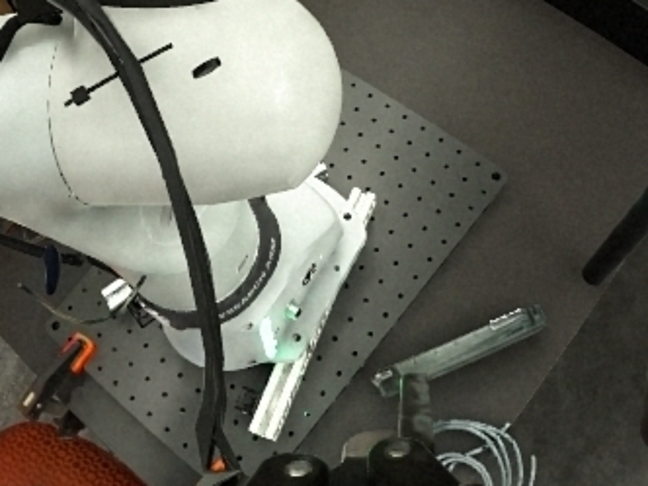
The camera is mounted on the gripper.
Prompt: In the wrist image, what vertical offset does the surface at (209, 129) have from the end effector's pointing axis?
Response: up 6.6 cm

Prompt: In the left-right direction, how far is the surface at (209, 129) from the fingers?
Response: left 11.8 cm

Prompt: how far ahead along the gripper direction is the surface at (209, 129)
Response: around 11.6 cm

